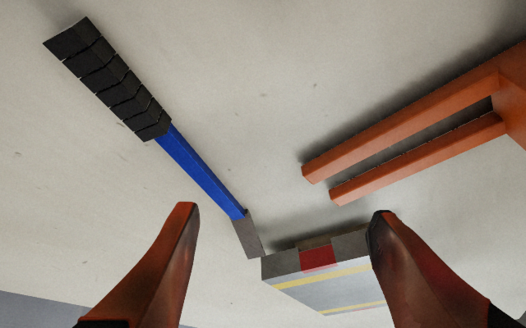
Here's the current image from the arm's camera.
Please check if the fingers are aligned to the pallet jack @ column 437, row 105 within 3.8 cm. (yes/no) No.
What's the spacing between the jaw tips and point column 314, row 276? I need it in cm. Roughly is fine. The gap is 16 cm.
whats the distance gripper tips -> point column 474, row 257
I need it in cm. Roughly is fine. I estimate 37 cm.
How far does the hand have to reach forward to get level with the pallet jack? I need it in cm. Roughly is fine. 5 cm forward.
What's the distance between the gripper's fingertips and point column 144, row 41? I need it in cm. Roughly is fine. The fingertips are 11 cm from point column 144, row 41.
